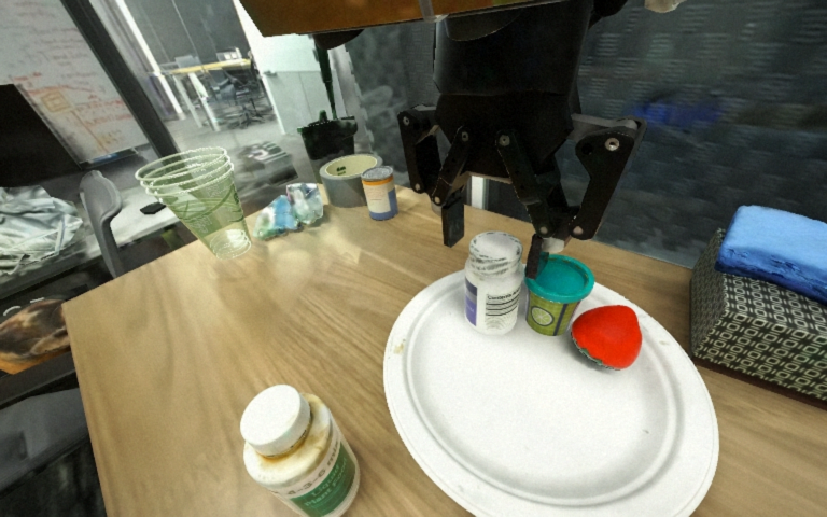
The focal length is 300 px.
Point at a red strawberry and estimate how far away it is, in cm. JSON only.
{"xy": [610, 346], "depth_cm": 20.9}
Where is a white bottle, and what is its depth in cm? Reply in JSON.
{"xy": [322, 450], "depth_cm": 14.3}
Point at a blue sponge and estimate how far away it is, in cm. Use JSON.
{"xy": [761, 247], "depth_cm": 20.3}
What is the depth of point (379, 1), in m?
0.081
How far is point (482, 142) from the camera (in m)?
0.178
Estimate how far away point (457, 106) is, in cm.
17.5
